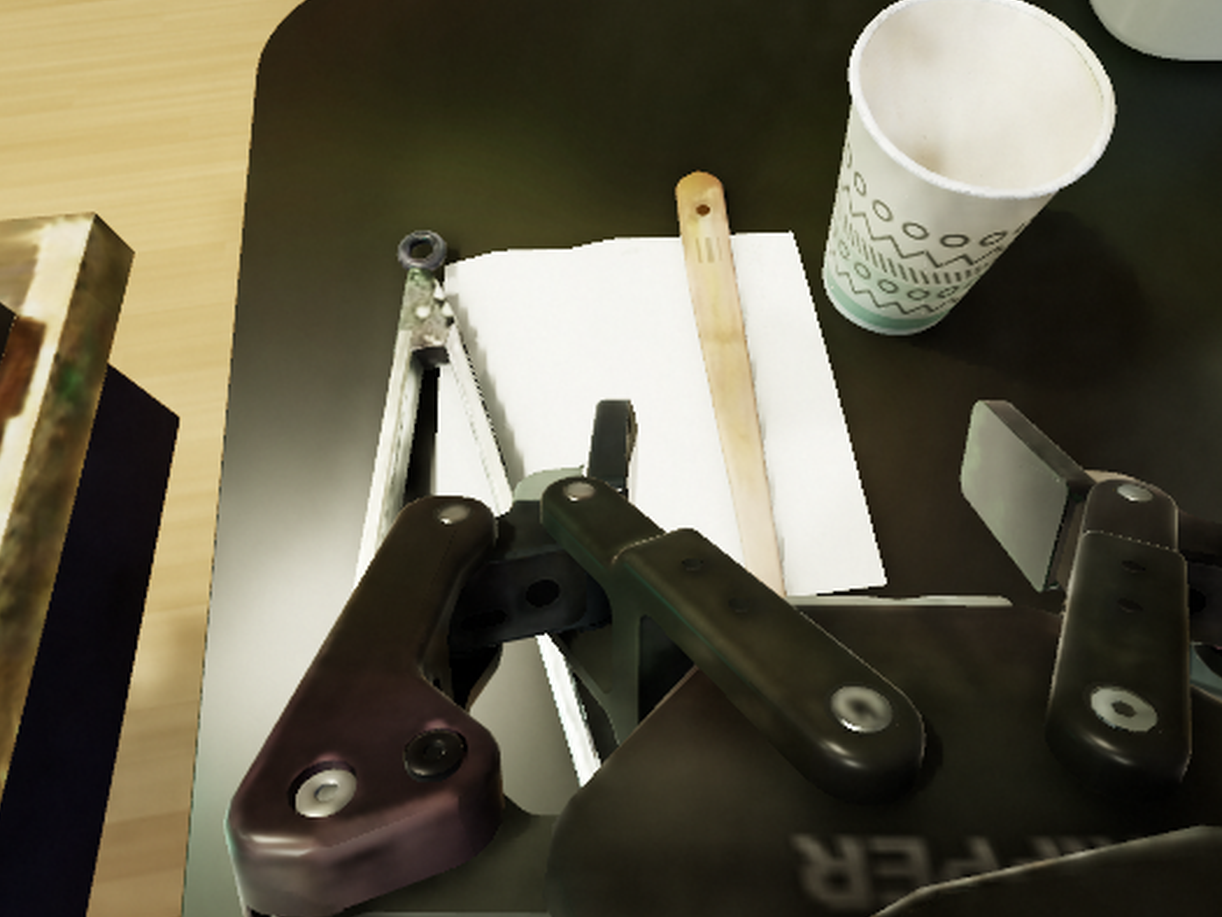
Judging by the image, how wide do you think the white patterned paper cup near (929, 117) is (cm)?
I'd estimate 7.9 cm.
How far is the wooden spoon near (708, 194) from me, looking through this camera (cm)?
It's 37.3 cm away.
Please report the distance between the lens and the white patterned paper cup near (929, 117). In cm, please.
I'd say 32.0 cm.
